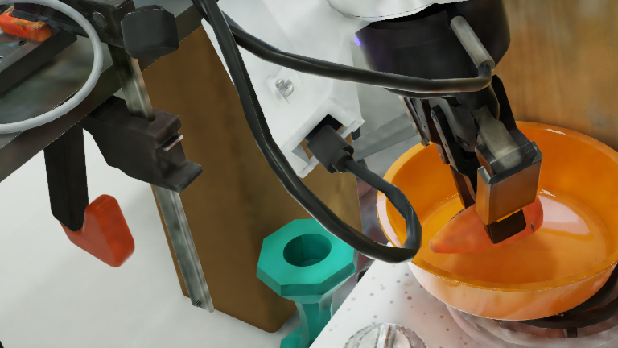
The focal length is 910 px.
Tell me the distance between the camera and the orange toy carrot at <463, 233>. Report lengths in m. Roughly is fine.
0.53 m

In the actual world, the spot at <323, 168> is how far from the orange toy carrot at <463, 233>? Report lengths in m. Roughly is fine.
0.80 m

What's the distance from my viewpoint to the spot at <437, 64>? Report lengths in m. Roughly is fine.
0.42 m

Compute the norm of the vector from the spot at <129, 70> to the spot at <28, 261>. Report lengths in m. Roughly is fine.
1.12 m

What distance separates the spot at <129, 129> from the camera? Report lengths in m. Roughly is fine.
0.52 m

If I'm looking through this camera, how far away is the spot at <67, 152>? Report lengths in m. Roughly is fine.
0.58 m

how far past the spot at <323, 168> is the spot at <51, 238>, depth-wise
Report lengths in m. Roughly is fine.
0.26 m

